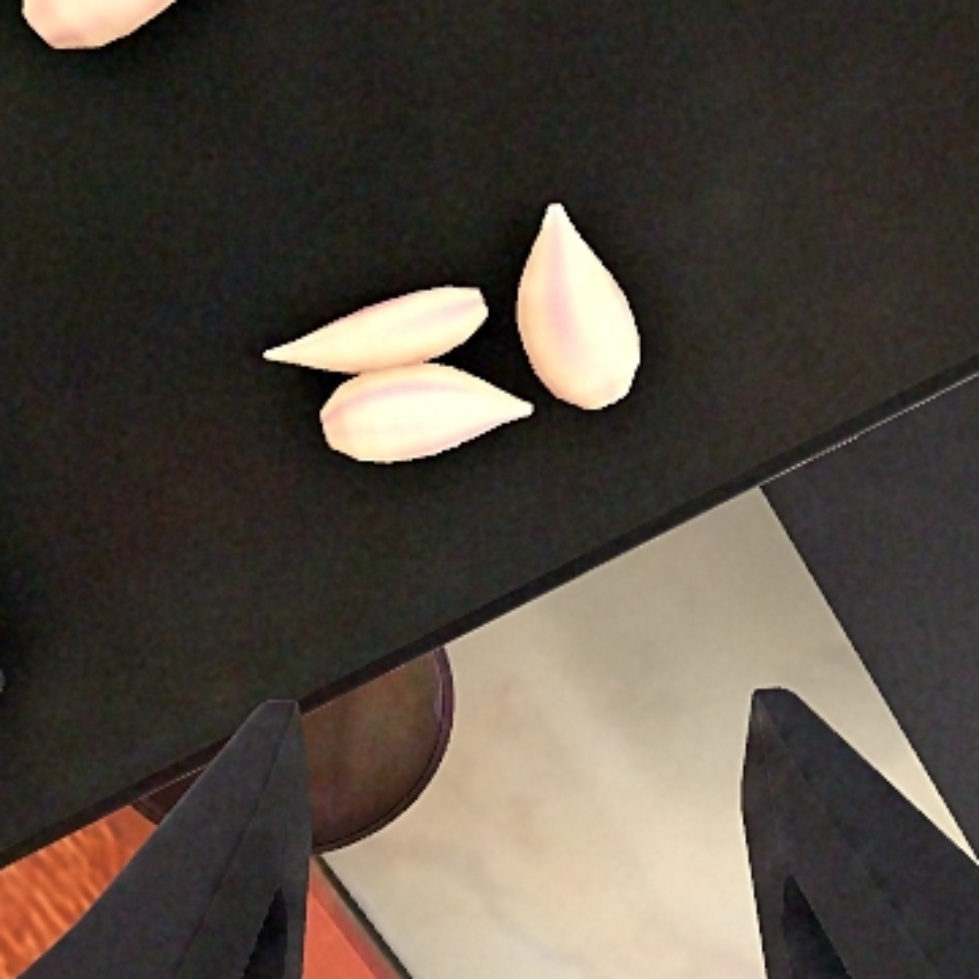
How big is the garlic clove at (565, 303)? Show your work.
Actual span ≈ 2.9 cm
Edge pixels: (534, 241), (614, 401)
Span in pixels = √((614 - 534)² + (401 - 241)²) = 179 px
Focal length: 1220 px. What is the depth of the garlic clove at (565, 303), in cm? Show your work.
Distance = focal length × actual span / span in pixels = 1220 × 2.9 / 179 = 19.8 cm
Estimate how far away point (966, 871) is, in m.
0.073
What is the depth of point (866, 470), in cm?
79.0
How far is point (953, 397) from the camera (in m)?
0.773
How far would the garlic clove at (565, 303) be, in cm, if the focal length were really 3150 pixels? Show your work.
Distance = focal length × actual span / span in pixels = 3150 × 2.9 / 179 = 51.0 cm
